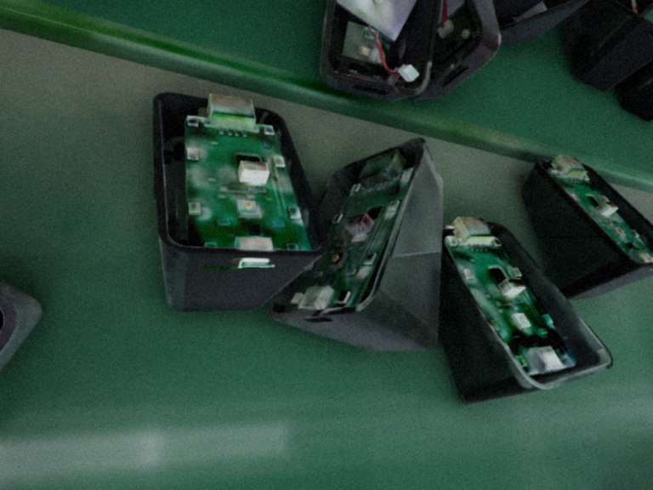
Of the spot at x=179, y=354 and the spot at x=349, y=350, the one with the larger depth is the spot at x=349, y=350.
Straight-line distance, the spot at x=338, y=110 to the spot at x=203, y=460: 5 in.
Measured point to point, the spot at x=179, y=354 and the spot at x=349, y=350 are 2 in apart.
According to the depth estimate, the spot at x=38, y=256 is 5 in from the camera.
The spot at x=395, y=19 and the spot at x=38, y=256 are 6 in apart.
